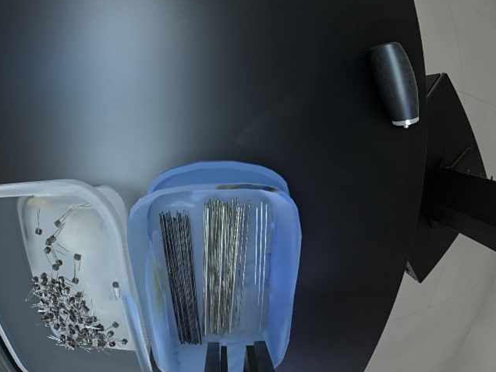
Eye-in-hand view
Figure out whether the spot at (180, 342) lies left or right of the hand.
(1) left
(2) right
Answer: (1)
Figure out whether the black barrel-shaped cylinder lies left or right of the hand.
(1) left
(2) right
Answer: (2)
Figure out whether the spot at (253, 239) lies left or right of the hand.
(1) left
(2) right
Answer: (2)
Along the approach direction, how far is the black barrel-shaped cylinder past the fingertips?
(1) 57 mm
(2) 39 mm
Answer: (1)
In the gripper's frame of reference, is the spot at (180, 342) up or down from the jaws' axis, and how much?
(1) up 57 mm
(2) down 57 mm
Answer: (2)
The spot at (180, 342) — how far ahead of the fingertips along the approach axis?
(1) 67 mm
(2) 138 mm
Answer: (1)
